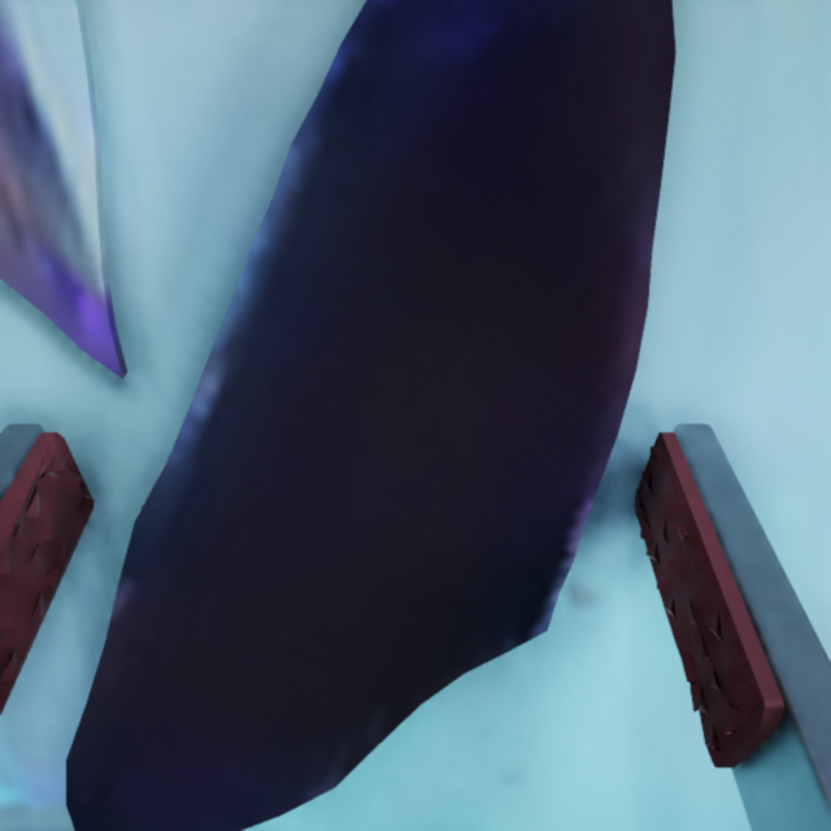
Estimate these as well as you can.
Check whether the end effector's approach axis comes within 1 inch of the point at (819, 235). Write 1 for yes and 0 for no.
0
Please say if the point at (783, 31) is on the left or right of the tool.
right
In the photo, does the point at (764, 75) appear to the left of the hand? Write 1 for yes and 0 for no.
0
How far forward along the approach axis does the point at (819, 235) sit relative to the gripper's fingertips?
0.8 inches
